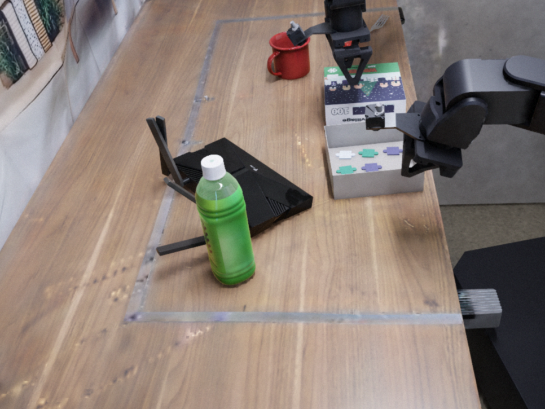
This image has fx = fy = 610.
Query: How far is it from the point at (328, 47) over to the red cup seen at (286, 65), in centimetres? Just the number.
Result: 19
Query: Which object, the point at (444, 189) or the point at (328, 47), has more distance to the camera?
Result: point at (444, 189)
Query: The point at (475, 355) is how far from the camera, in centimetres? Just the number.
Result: 166
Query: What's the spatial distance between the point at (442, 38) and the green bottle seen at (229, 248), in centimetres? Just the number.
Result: 131
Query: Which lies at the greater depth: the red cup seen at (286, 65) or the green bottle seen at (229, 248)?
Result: red cup
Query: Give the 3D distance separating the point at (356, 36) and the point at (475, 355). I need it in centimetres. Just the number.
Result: 102
